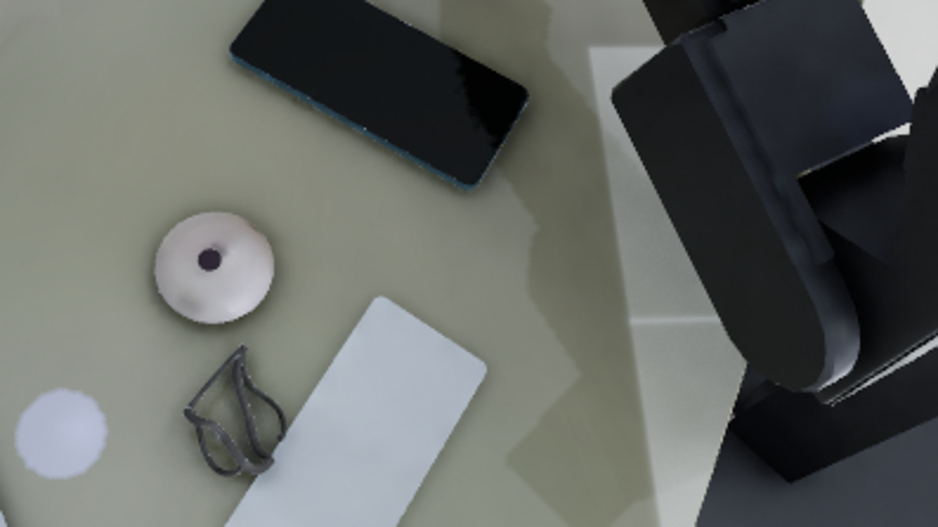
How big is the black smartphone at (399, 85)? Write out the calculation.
Actual size ≈ 16.3 cm
Edge pixels: (258, 7), (503, 143)
Size in pixels = √((503 - 258)² + (143 - 7)²) = 280 px
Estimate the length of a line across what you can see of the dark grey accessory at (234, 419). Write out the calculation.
Actual size ≈ 5.3 cm
Edge pixels: (210, 376), (264, 472)
Size in pixels = √((264 - 210)² + (472 - 376)²) = 110 px
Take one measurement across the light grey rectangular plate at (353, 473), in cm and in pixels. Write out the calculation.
Actual size ≈ 7.0 cm
Edge pixels: (295, 420), (413, 498)
Size in pixels = √((413 - 295)² + (498 - 420)²) = 141 px
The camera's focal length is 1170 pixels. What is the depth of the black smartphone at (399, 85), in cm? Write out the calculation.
Distance = focal length × actual size / size in pixels = 1170 × 16.3 / 280 = 68.1 cm
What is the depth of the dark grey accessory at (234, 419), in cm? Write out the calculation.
Distance = focal length × actual size / size in pixels = 1170 × 5.3 / 110 = 56.4 cm
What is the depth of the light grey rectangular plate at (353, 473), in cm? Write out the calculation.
Distance = focal length × actual size / size in pixels = 1170 × 7.0 / 141 = 58.1 cm
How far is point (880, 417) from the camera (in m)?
0.92
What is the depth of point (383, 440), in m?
0.59
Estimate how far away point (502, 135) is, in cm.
66.2
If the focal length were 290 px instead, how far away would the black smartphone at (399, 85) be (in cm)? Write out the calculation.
Distance = focal length × actual size / size in pixels = 290 × 16.3 / 280 = 16.9 cm
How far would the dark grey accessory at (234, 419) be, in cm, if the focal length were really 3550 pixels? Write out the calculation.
Distance = focal length × actual size / size in pixels = 3550 × 5.3 / 110 = 171.0 cm
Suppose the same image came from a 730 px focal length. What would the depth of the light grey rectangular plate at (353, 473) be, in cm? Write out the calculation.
Distance = focal length × actual size / size in pixels = 730 × 7.0 / 141 = 36.2 cm
